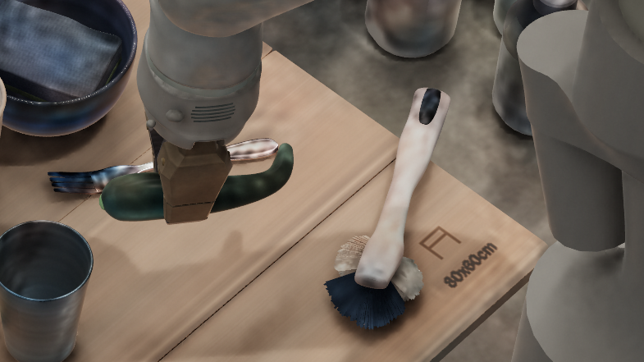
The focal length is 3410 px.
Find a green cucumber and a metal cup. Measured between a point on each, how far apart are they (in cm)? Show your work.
Green cucumber: at (137, 203), depth: about 250.2 cm
Metal cup: at (26, 277), depth: about 256.3 cm
Gap in the image plane: about 10.4 cm
Depth gap = 256.3 - 250.2 = 6.1 cm
Straight-line distance = sqrt(gap in the image plane^2 + depth gap^2) = sqrt(10.4^2 + 6.1^2) = 12.1 cm
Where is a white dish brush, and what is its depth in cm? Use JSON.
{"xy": [373, 277], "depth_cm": 259.1}
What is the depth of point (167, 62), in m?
2.376
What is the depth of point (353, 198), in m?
2.691
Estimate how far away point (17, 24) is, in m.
2.699
